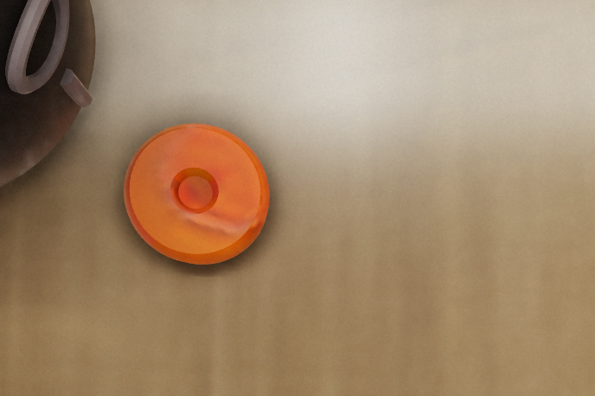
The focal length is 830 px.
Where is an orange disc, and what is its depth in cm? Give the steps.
Pixel: (204, 215)
Edges: (123, 194), (268, 194)
Apparent size = 268 − 123 = 145 px
Actual size ≈ 3.9 cm
Depth = focal length × actual size / apparent size = 830 × 3.9 / 145 = 22.3 cm
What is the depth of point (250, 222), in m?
0.22
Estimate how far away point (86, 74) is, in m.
0.22
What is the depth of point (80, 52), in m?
0.20
